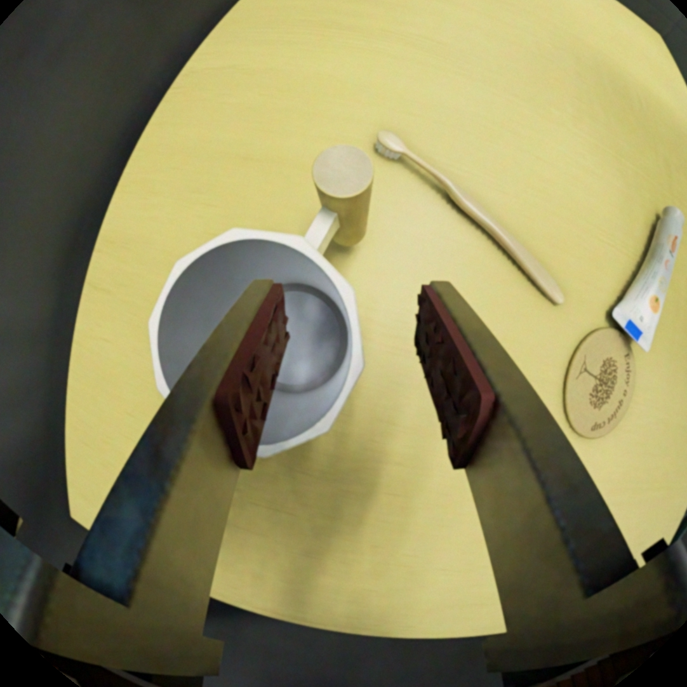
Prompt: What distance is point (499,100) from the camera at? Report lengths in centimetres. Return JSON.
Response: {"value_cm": 20.1}

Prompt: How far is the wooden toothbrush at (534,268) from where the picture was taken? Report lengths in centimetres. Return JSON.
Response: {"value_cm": 19.6}

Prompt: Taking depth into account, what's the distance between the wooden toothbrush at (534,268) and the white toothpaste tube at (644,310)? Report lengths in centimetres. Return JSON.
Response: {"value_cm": 12.3}

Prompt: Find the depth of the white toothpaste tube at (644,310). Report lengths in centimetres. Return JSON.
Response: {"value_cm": 18.0}

